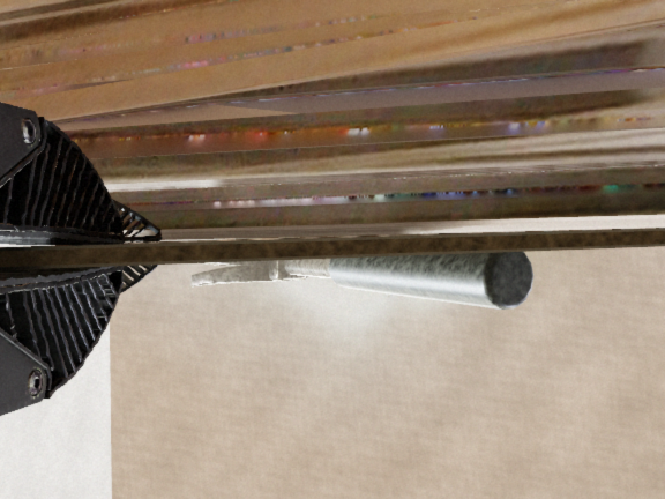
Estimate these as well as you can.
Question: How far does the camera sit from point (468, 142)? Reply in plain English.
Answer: The depth of point (468, 142) is 0.36 metres.

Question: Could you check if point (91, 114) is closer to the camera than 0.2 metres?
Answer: No

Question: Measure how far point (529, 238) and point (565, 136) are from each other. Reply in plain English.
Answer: From point (529, 238) to point (565, 136) it is 0.20 metres.

